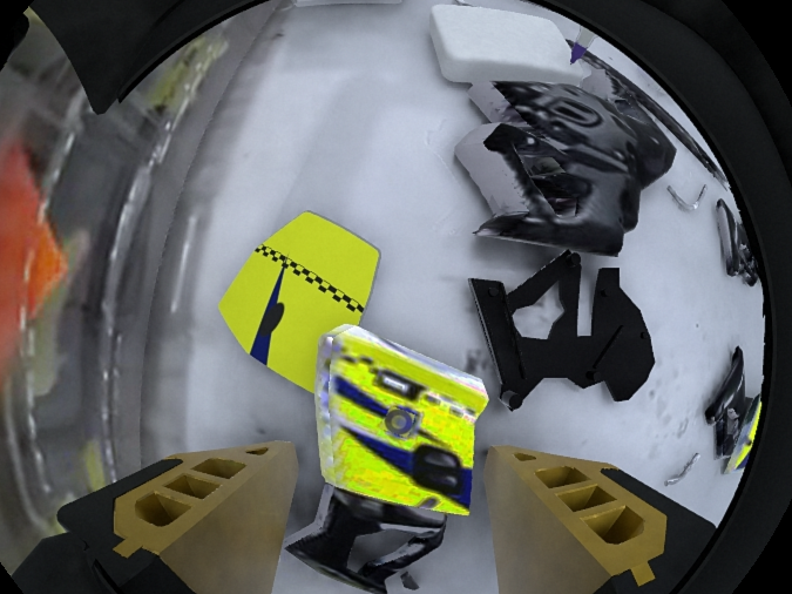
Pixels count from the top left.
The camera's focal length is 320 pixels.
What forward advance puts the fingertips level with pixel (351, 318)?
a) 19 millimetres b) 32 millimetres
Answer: a
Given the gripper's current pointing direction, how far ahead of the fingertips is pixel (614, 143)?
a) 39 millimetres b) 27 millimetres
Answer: b
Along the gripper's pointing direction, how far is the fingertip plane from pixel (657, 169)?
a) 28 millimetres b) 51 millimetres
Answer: a
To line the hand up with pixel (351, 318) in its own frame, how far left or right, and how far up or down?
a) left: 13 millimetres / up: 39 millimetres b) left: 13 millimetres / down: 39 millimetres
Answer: a
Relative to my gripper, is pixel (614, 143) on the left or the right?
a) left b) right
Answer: b
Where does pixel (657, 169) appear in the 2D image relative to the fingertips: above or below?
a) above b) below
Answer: a
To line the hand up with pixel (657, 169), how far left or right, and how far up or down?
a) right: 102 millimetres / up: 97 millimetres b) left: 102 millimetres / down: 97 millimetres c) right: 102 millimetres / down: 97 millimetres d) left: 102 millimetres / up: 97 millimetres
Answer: a
